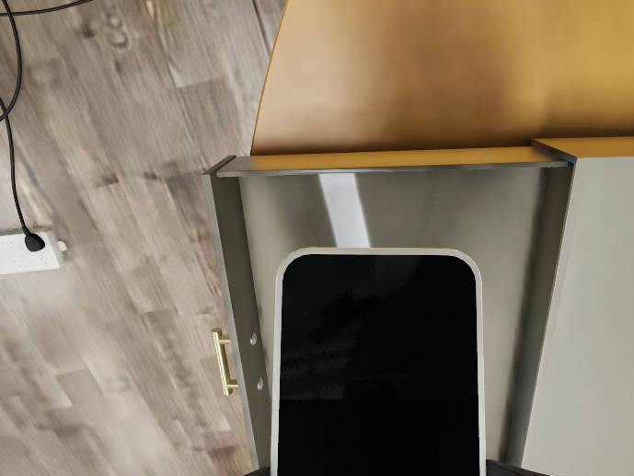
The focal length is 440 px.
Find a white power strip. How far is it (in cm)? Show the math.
Location: (44, 253)
Edge pixels: (30, 229), (34, 270)
Apparent size = √((34 − 30)² + (270 − 229)²) = 41 px
Actual size ≈ 10.0 cm
Depth = focal length × actual size ÷ apparent size = 440 × 10.0 ÷ 41 = 107.3 cm
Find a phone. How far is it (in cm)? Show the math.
Location: (397, 439)
Edge pixels: (272, 388), (484, 388)
Apparent size = 484 − 272 = 212 px
Actual size ≈ 7.8 cm
Depth = focal length × actual size ÷ apparent size = 440 × 7.8 ÷ 212 = 16.2 cm
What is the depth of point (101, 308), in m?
1.122
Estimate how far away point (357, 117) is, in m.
0.227
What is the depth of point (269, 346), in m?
0.281
